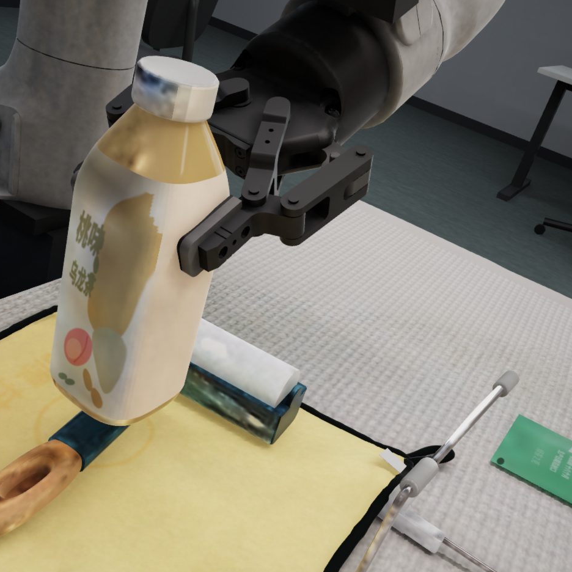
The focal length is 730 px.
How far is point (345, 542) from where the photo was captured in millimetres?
427

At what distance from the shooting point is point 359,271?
0.808m

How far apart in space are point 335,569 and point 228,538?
62 mm

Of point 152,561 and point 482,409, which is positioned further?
point 152,561

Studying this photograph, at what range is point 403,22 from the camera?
387 mm

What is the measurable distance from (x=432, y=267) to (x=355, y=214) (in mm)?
143

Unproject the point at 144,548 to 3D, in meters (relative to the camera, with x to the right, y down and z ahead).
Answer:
(-0.075, 0.139, 0.386)

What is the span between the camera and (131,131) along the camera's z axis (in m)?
0.309

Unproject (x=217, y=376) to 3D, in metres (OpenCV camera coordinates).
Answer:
(-0.046, 0.061, 0.489)

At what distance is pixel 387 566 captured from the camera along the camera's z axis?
431mm

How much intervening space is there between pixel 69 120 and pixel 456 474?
0.454 m

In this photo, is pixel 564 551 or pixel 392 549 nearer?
pixel 392 549

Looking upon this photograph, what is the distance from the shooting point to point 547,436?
606mm

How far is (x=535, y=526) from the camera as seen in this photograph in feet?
1.655

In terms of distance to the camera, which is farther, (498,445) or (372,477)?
(498,445)

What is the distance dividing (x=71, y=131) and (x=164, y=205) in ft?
1.343

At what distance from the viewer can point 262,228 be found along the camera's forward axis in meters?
0.343
